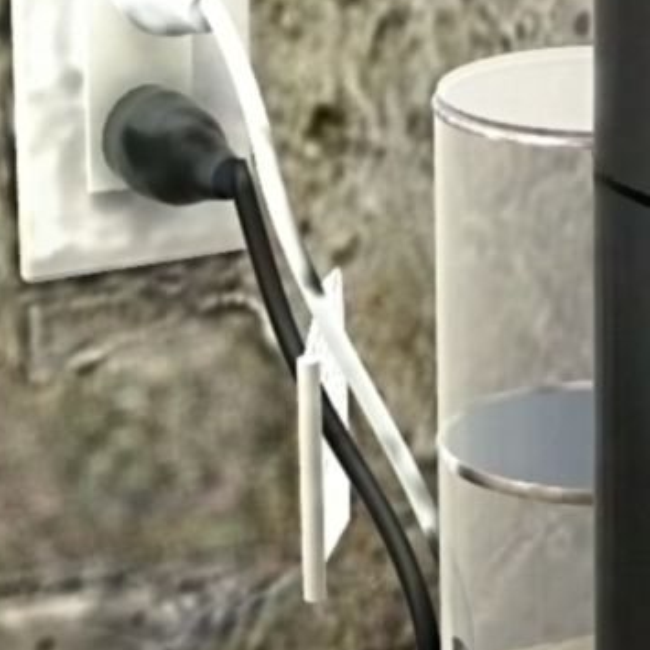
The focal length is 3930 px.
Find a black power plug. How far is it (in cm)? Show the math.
Position in the image: (195, 165)
Edges: (158, 203), (184, 93)
Size in pixels = sqrt((184 - 158)^2 + (203 - 93)^2) = 113 px
Physical size ≈ 3.2 cm
Distance = focal length * physical size / size in pixels = 3930 * 3.2 / 113 = 111.3 cm
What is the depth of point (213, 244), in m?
1.150
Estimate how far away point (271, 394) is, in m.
1.178
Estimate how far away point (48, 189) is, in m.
1.126
